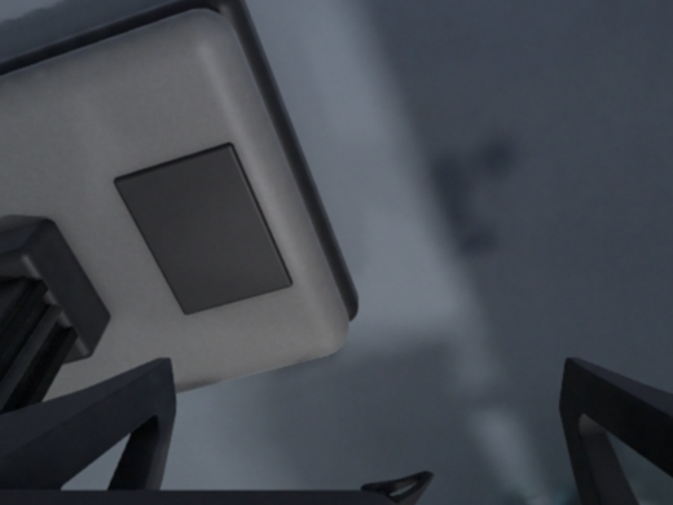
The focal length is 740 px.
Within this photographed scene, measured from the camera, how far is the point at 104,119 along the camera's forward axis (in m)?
0.830

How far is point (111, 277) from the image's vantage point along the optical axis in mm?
932

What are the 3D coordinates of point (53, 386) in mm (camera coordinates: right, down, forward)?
(-389, 185, 1024)

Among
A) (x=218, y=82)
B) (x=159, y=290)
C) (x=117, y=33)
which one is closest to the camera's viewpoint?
(x=218, y=82)

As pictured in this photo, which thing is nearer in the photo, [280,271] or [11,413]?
[11,413]

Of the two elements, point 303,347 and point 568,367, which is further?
point 303,347

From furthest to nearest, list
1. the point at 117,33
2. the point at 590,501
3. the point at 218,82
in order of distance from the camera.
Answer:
the point at 117,33, the point at 218,82, the point at 590,501

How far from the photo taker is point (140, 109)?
822mm

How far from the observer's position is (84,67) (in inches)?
31.94

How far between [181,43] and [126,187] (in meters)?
0.181

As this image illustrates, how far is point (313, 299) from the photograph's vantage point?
945 mm

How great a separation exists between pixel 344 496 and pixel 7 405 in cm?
74.2

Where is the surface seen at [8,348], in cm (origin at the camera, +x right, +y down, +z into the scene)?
(-32.7, 9.6, 74.4)

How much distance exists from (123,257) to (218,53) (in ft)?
0.929

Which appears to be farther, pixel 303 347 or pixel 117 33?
pixel 303 347

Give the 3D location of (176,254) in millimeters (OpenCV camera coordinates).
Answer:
(-194, 3, 905)

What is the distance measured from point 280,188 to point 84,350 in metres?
0.303

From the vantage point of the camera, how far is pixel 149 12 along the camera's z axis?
2.858ft

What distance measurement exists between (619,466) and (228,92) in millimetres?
723

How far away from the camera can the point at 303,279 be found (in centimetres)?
92.9

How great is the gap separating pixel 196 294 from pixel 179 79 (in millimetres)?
271

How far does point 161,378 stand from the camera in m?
0.159

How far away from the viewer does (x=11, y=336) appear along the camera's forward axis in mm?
753
